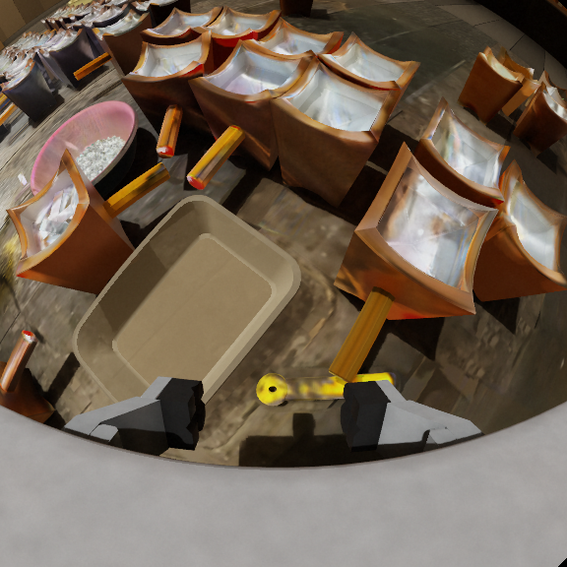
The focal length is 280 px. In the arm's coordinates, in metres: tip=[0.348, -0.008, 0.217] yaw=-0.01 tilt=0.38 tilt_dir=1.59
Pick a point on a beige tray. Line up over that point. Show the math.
Beige tray: at (199, 304)
Spot straight below the gripper: (273, 370)
Gap right in the picture ~ -0.075 m
Gap up in the picture ~ 0.063 m
Picture right, in the arm's axes = (cos(yaw), sin(yaw)) = (cos(-0.01), sin(-0.01)) = (1.000, -0.010)
Picture up, in the arm's axes = (-sin(yaw), cos(yaw)) = (0.010, 1.000)
Move = gap right * picture right + gap up * picture up = -0.075 * (1.000, -0.010) + 0.063 * (0.010, 1.000) = (-0.074, 0.064) m
New position = tip + move = (0.348, -0.008) + (-0.074, 0.064) = (0.274, 0.056) m
Distance to move = sqrt((-0.074)**2 + 0.064**2) = 0.098 m
Lined up before moving (within 0.02 m)? 0.098 >= 0.02, so no
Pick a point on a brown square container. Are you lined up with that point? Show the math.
Brown square container: at (331, 143)
Spot straight below the gripper: (273, 370)
Gap right in the picture ~ 0.044 m
Gap up in the picture ~ 0.177 m
Picture right, in the arm's axes = (cos(yaw), sin(yaw)) = (cos(-0.01), sin(-0.01)) = (1.000, -0.010)
Picture up, in the arm's axes = (-sin(yaw), cos(yaw)) = (0.010, 1.000)
Move = gap right * picture right + gap up * picture up = 0.044 * (1.000, -0.010) + 0.177 * (0.010, 1.000) = (0.046, 0.177) m
New position = tip + move = (0.348, -0.008) + (0.046, 0.177) = (0.394, 0.169) m
Distance to move = sqrt(0.046**2 + 0.177**2) = 0.183 m
Lined up (within 0.02 m)? 0.183 >= 0.02, so no
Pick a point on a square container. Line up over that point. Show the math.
Square container: at (417, 219)
Spot straight below the gripper: (273, 370)
Gap right in the picture ~ 0.112 m
Gap up in the picture ~ 0.115 m
Picture right, in the arm's axes = (cos(yaw), sin(yaw)) = (cos(-0.01), sin(-0.01)) = (1.000, -0.010)
Picture up, in the arm's axes = (-sin(yaw), cos(yaw)) = (0.010, 1.000)
Move = gap right * picture right + gap up * picture up = 0.112 * (1.000, -0.010) + 0.115 * (0.010, 1.000) = (0.113, 0.114) m
New position = tip + move = (0.348, -0.008) + (0.113, 0.114) = (0.461, 0.106) m
Distance to move = sqrt(0.113**2 + 0.114**2) = 0.161 m
Lined up before moving (within 0.02 m)? 0.161 >= 0.02, so no
